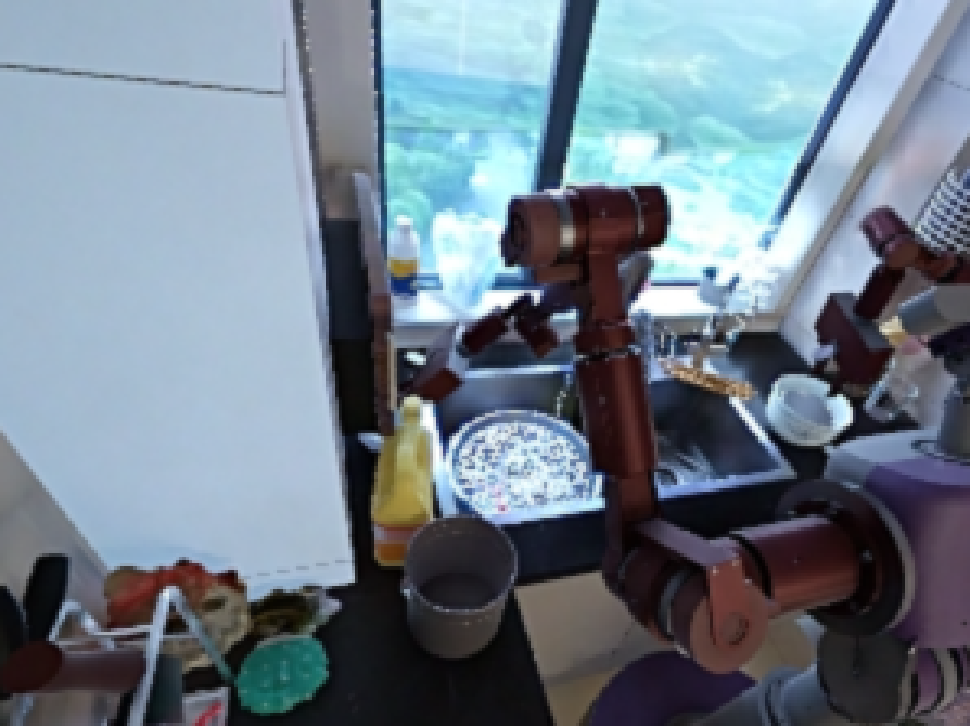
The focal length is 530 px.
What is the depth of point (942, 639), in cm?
59.7
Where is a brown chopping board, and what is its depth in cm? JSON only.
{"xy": [382, 363], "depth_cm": 70.3}
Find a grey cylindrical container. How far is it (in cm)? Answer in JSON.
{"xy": [463, 603], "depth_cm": 82.7}
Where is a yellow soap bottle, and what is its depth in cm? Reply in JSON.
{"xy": [398, 486], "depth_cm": 71.1}
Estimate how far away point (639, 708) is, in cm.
126.0
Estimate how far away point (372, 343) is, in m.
0.700
